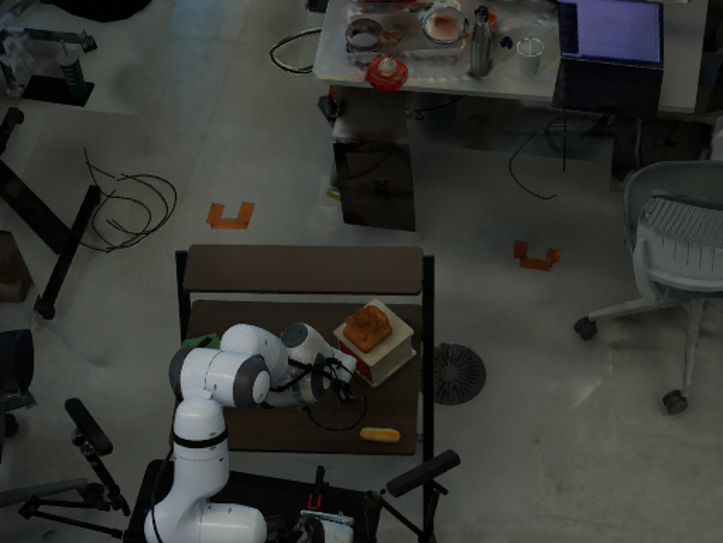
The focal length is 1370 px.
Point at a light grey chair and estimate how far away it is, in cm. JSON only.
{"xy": [658, 215], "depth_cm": 380.3}
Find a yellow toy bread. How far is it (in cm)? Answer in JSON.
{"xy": [389, 436], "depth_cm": 343.0}
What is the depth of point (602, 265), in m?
4.558
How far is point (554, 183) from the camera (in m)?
4.768
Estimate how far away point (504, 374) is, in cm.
435.0
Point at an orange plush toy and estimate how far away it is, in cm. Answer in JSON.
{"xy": [362, 333], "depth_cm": 344.0}
